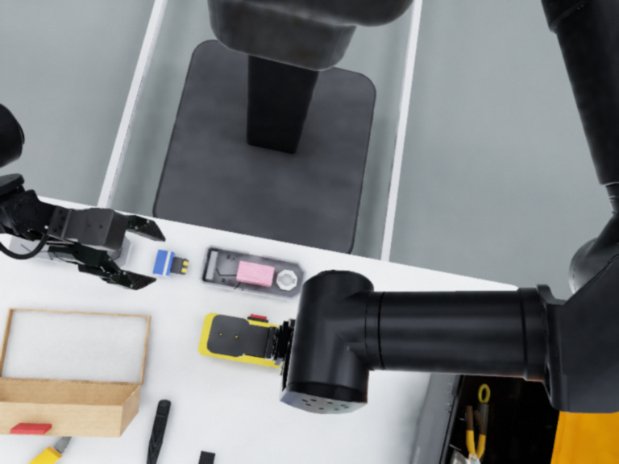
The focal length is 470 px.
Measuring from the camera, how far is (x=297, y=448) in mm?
833

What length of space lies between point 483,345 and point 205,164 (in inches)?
42.69

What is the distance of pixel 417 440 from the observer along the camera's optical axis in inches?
33.41

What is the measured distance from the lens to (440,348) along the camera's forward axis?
1.314 ft

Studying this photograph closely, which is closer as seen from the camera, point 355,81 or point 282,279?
point 282,279

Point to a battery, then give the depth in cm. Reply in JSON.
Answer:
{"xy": [173, 263], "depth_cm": 85.1}

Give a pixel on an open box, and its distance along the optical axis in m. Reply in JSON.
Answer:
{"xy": [26, 351], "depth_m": 0.802}

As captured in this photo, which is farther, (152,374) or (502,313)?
(152,374)

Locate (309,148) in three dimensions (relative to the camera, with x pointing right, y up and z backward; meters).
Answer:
(-0.001, 0.247, -1.391)

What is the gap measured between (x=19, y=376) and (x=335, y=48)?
73.4 cm

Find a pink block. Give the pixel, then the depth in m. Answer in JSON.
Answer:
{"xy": [261, 275], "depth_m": 0.848}

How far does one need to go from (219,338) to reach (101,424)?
26.0 centimetres

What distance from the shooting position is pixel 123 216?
592mm

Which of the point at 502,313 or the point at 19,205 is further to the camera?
the point at 19,205

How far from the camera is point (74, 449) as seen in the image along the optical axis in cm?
78.6

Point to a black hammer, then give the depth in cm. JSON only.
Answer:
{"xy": [163, 415], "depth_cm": 79.5}

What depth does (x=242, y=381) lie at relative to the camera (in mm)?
844

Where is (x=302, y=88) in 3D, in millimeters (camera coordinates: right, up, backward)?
(-15, 309, -1010)

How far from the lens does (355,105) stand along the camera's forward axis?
1.440m

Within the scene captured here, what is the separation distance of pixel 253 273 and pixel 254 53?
391 mm

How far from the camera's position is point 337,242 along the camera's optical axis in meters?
1.344
